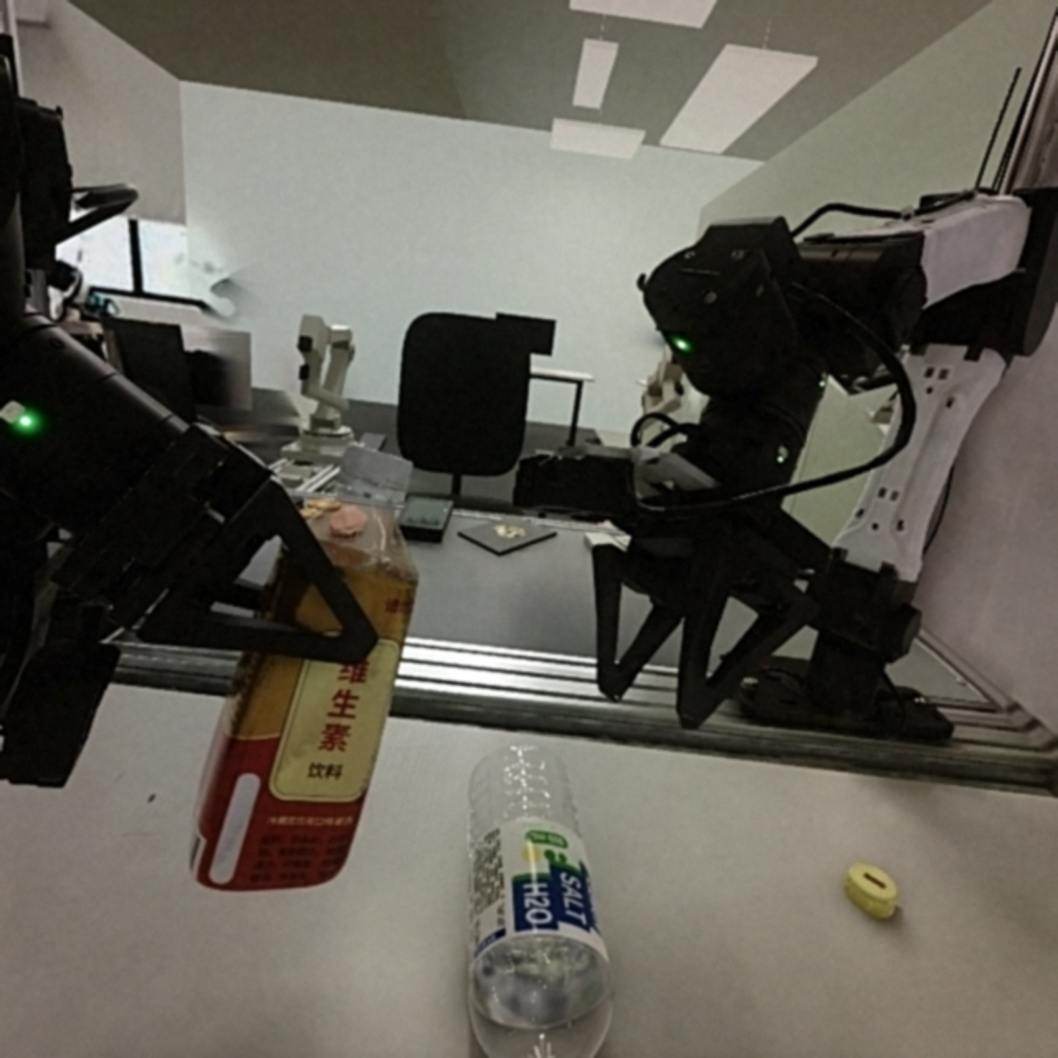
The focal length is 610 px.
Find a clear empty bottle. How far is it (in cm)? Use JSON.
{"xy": [567, 976], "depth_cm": 27.1}
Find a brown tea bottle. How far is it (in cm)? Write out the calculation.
Location: (265, 794)
Edges: (235, 668), (388, 712)
Apparent size = √((388 − 235)² + (712 − 668)²) = 159 px
Actual size ≈ 6.7 cm
Depth = focal length × actual size / apparent size = 610 × 6.7 / 159 = 25.7 cm
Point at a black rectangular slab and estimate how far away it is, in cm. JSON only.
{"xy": [414, 524], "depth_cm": 90.2}
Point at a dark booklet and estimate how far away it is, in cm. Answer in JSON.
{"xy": [524, 533], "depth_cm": 97.5}
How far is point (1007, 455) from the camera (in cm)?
67.7
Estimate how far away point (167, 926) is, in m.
0.334
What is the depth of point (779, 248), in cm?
28.3
